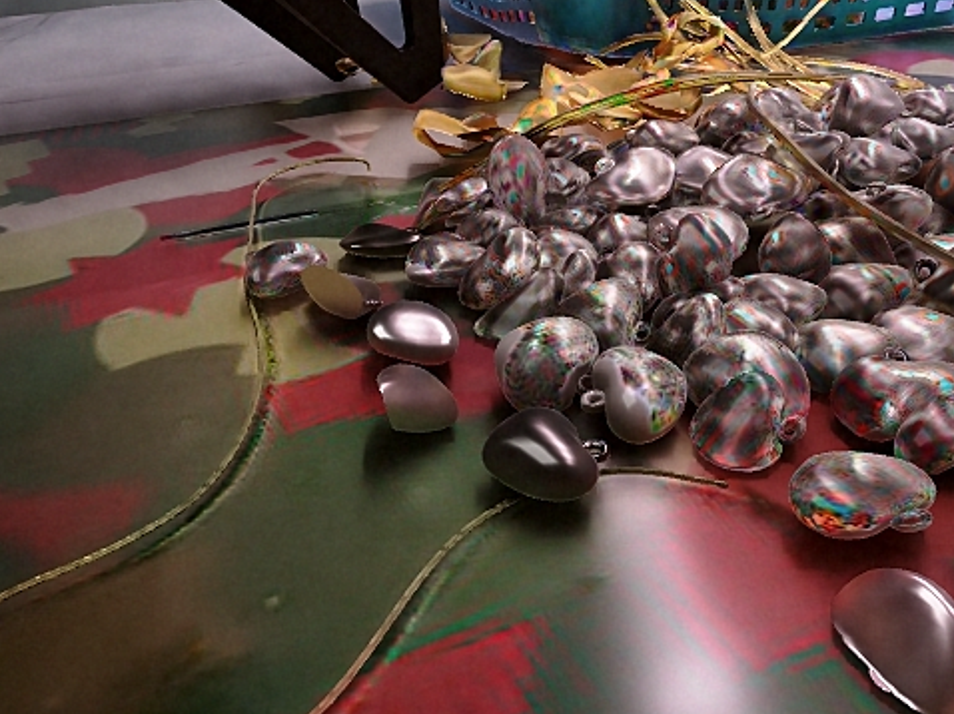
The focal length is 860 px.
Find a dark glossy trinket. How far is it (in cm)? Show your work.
Pixel: (525, 437)
Opposite edges: (495, 429), (596, 480)
Size in pixels = sqrt((596 - 495)**2 + (480 - 429)**2) = 113 px
True size ~ 1.4 cm
Depth = focal length * true size / size in pixels = 860 * 1.4 / 113 = 10.7 cm
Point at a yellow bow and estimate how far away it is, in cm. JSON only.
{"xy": [489, 58], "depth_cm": 26.9}
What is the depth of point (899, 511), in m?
0.094
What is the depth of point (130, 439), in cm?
12.1
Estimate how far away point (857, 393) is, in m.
0.113
